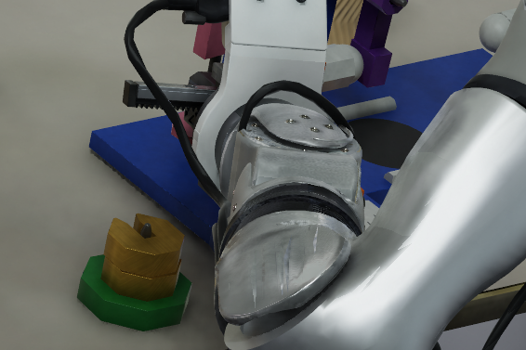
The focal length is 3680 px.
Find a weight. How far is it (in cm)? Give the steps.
Pixel: (151, 257)
Edge pixels: (106, 235), (181, 254)
Size in pixels = √((181 − 106)² + (254 − 235)²) = 77 px
True size ≈ 3.7 cm
Depth = focal length × true size ÷ size in pixels = 3680 × 3.7 ÷ 77 = 176.8 cm
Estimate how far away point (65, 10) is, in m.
2.069
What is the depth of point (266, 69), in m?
1.698
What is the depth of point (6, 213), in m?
1.857
